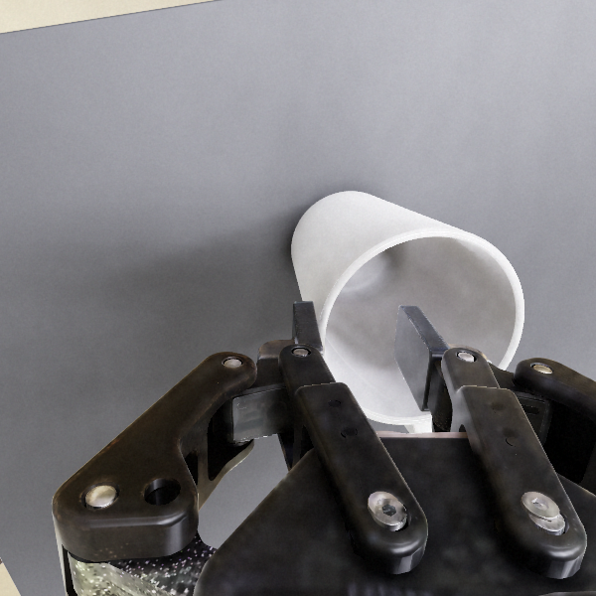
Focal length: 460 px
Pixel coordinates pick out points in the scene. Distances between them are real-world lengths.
**Question:** How far would I have to move to get from the spot at (355, 366) to the spot at (259, 340) in a straight line?
**Answer:** about 10.3 centimetres

**Question:** farther from camera: the spot at (165, 145) or the spot at (580, 192)?
**Answer:** the spot at (580, 192)

**Question:** How far does the camera sit from the spot at (309, 155)?
**Answer:** about 27.0 centimetres

**Question:** What's the depth of the spot at (355, 366) in this frame?
**Answer:** about 22.4 centimetres

**Question:** Is the spot at (4, 249) less than 50 centimetres away from where the picture was taken? Answer yes or no.
**Answer:** yes

**Question:** For my depth test, please say which of the spot at (259, 340) and the spot at (208, 148) is the farther object.
**Answer:** the spot at (259, 340)

